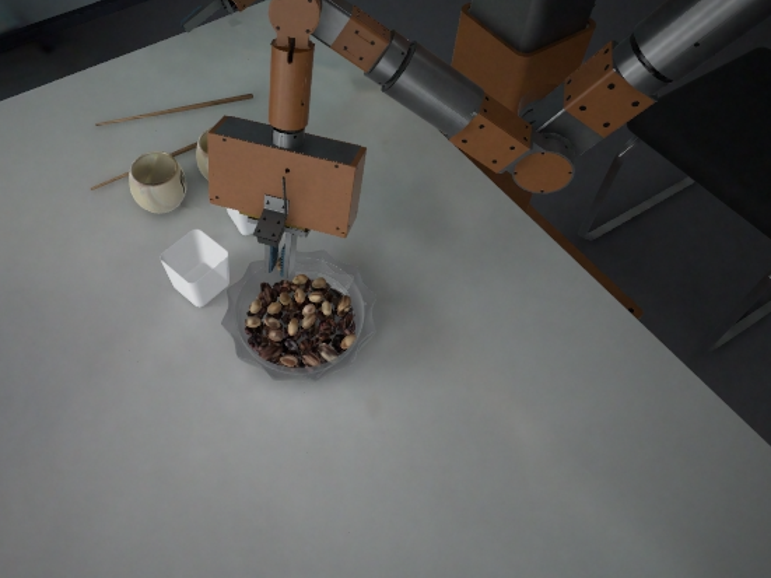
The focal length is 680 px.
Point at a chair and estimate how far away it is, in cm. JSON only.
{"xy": [752, 101], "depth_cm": 146.4}
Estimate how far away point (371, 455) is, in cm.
74.3
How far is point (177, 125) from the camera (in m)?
1.055
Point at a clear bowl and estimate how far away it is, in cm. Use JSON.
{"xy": [245, 294], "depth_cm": 82.6}
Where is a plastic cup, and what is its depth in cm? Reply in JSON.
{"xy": [197, 252], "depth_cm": 88.2}
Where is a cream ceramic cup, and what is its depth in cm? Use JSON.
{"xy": [164, 177], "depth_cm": 97.8}
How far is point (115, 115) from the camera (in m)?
1.071
